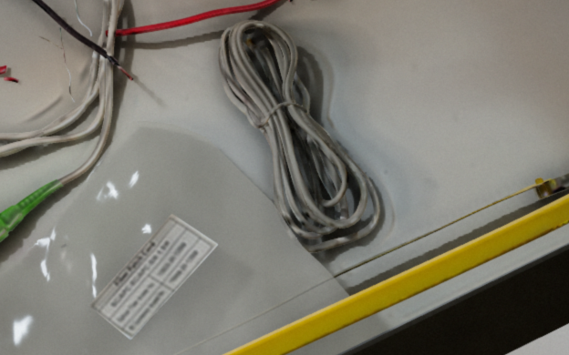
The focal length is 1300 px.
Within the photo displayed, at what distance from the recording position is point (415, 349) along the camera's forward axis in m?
1.328

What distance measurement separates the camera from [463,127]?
0.616 m

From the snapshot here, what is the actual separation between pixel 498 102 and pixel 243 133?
0.123 metres

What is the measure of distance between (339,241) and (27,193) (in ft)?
0.483

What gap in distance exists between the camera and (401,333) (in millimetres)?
1333

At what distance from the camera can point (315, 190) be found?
0.600 metres

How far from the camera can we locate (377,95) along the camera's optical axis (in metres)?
0.620

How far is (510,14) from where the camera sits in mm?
631

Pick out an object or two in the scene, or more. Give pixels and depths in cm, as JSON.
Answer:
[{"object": "black wire", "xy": [67, 27], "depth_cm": 61.6}, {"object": "white fibre cable coil", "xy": [3, 226], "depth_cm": 59.4}]

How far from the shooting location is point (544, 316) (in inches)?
52.69

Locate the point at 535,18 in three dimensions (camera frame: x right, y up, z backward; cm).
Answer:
(12.2, 7.7, -63.0)

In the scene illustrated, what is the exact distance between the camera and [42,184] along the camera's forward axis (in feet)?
1.991

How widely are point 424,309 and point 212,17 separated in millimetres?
174

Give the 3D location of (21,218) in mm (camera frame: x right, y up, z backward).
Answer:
(-121, -19, -596)

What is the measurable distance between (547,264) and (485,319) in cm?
8.9

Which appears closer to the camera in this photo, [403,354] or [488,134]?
[488,134]

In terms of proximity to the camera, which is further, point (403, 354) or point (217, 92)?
point (403, 354)

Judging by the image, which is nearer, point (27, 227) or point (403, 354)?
point (27, 227)
